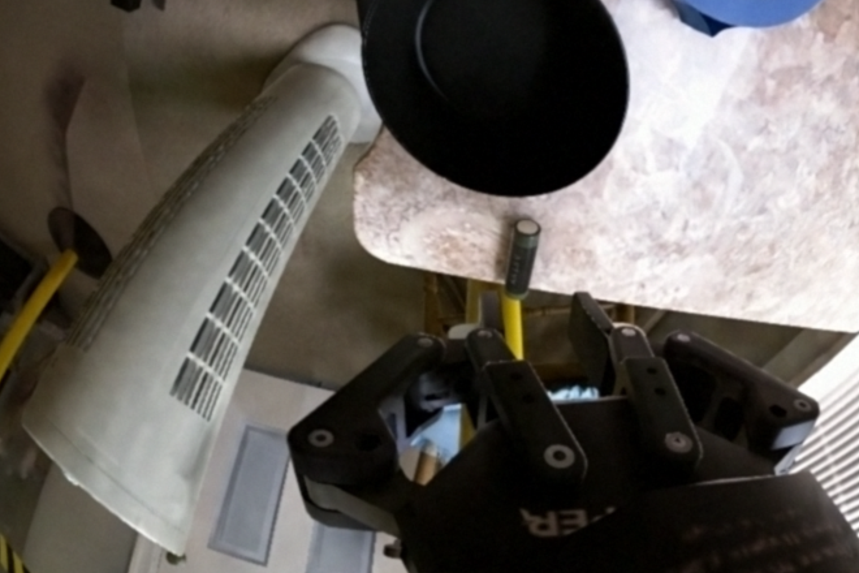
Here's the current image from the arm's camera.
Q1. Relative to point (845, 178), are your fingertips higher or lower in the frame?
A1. lower

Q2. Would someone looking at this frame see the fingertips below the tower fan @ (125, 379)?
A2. no

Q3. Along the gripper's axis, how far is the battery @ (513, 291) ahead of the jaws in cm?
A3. 5.1 centimetres

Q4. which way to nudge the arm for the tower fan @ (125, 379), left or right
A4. left

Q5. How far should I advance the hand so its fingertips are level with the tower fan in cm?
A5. 2.1 centimetres

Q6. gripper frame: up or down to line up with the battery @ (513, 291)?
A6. down

